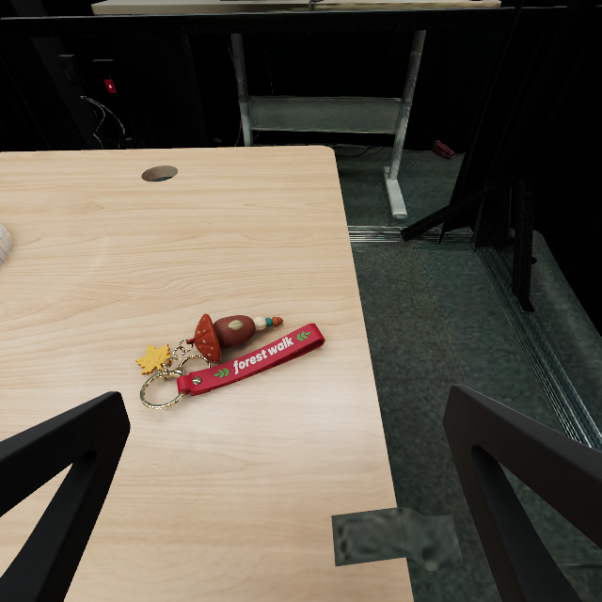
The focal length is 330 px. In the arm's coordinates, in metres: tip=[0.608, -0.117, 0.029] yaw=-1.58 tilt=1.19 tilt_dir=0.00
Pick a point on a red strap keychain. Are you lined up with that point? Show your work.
Red strap keychain: at (307, 338)
Spot straight below the gripper: (296, 504)
Offset right in the image: about 0.007 m
Offset up in the image: about 0.104 m
Image right, in the arm's axes = (cos(yaw), sin(yaw)) = (cos(-1.58), sin(-1.58)) = (-0.009, -1.000)
Image up, in the arm's axes = (-sin(yaw), cos(yaw)) = (1.000, -0.009)
Move = offset right * image right + offset up * image up = 0.007 * (-0.009, -1.000) + 0.104 * (1.000, -0.009) = (0.104, -0.008) m
New position = tip + move = (0.608, -0.117) + (0.104, -0.008) = (0.712, -0.125) m
Length of the move = sqrt(0.104^2 + (-0.008)^2) = 0.104 m
Lined up (within 0.02 m)? 0.104 >= 0.02, so no
